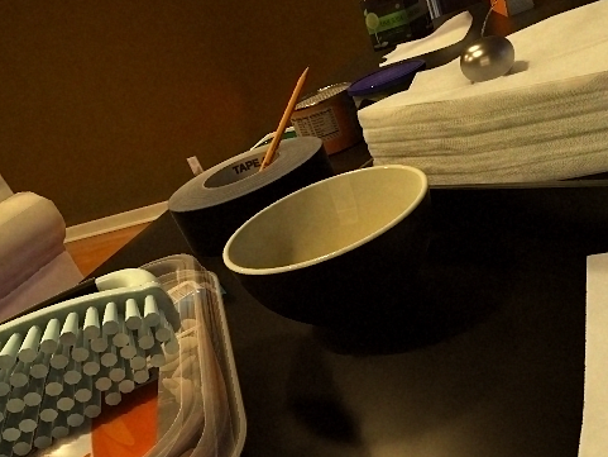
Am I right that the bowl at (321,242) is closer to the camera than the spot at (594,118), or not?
no

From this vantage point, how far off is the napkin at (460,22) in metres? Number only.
1.164

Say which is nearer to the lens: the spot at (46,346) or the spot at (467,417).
spot at (46,346)

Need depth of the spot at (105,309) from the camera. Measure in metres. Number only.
0.200

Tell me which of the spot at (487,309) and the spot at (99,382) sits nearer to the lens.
spot at (99,382)

